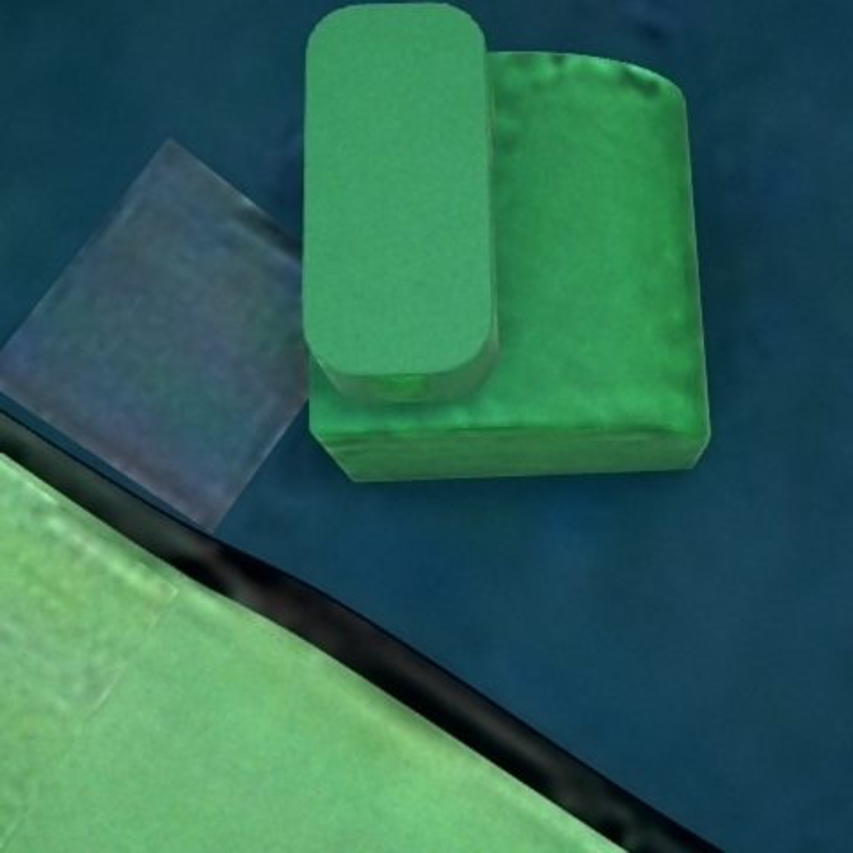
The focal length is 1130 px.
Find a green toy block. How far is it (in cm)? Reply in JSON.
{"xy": [427, 150], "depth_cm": 16.2}
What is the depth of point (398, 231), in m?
0.16
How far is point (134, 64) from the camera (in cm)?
22.4
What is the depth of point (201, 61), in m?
0.22
